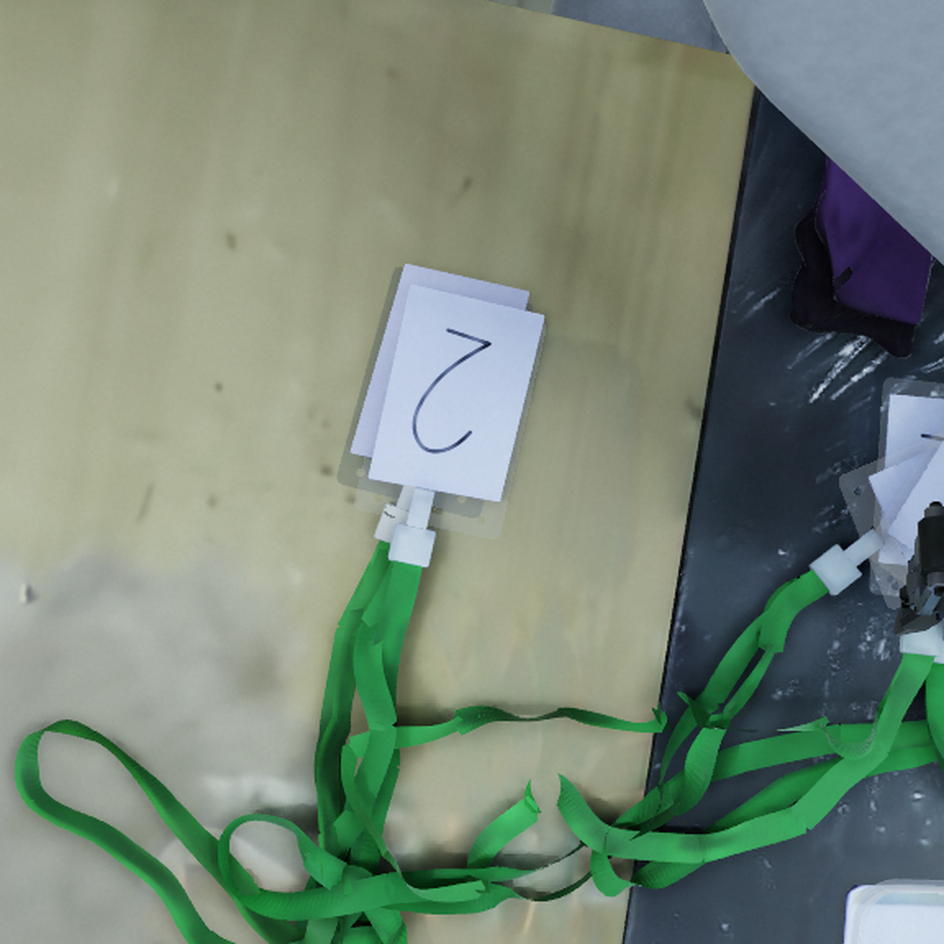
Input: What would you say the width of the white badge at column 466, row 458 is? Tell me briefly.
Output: Probably around 0.077 m.
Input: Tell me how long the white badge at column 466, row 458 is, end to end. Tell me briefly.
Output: Estimated 0.143 m.
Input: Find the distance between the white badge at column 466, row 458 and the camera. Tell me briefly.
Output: About 0.634 m from the camera.
